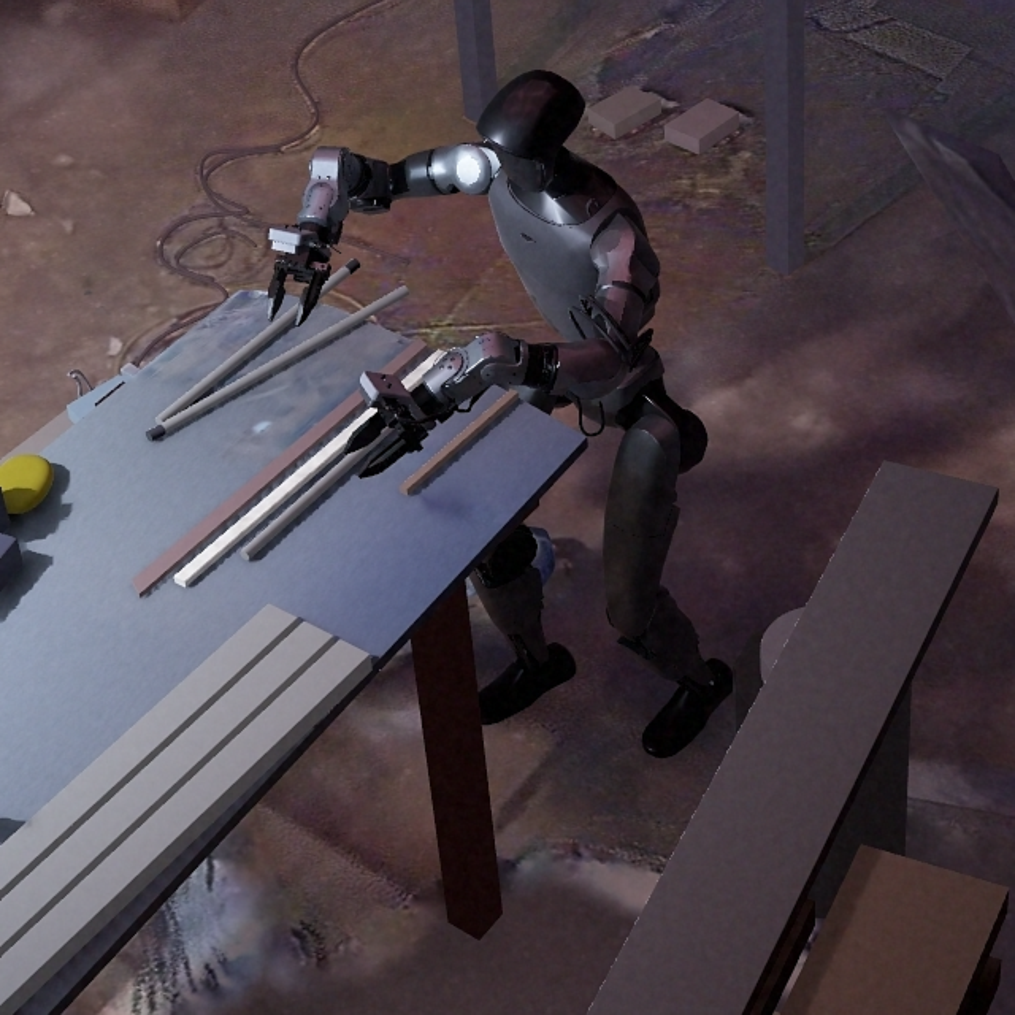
So how far is the white lath at pixel (278,500) from the small block at pixel (712,118)?
~6.7 feet.

For my depth test, please say which of the dusty-pink strip at pixel (283,462) and the small block at pixel (712,118) is the farther object.
The small block.

Check the length of the small block at pixel (712,118).
~0.4 feet.

